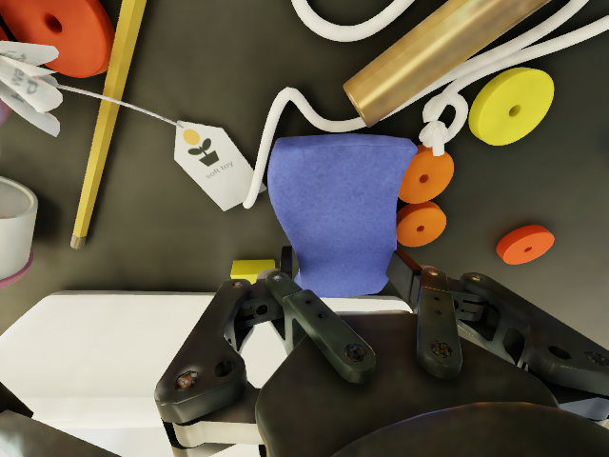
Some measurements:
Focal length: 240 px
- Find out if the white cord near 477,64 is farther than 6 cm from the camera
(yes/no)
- yes
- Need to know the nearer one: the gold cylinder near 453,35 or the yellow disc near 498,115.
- the gold cylinder
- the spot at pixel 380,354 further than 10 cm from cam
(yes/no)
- no
